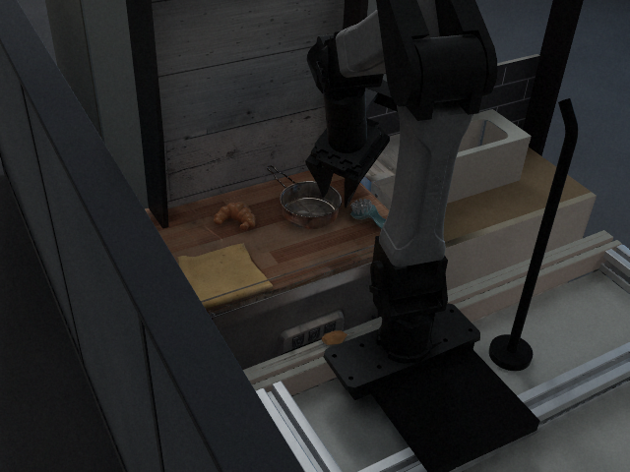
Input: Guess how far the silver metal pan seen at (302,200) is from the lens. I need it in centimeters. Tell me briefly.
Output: I'd say 123.4 cm.
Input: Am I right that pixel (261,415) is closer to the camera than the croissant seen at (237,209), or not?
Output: yes
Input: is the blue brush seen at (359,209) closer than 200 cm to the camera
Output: yes
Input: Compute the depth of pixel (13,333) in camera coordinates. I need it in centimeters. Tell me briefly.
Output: It's 167.8 cm away.
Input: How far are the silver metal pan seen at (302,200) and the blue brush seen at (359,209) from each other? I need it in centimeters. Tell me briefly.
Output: That's roughly 10.1 cm.
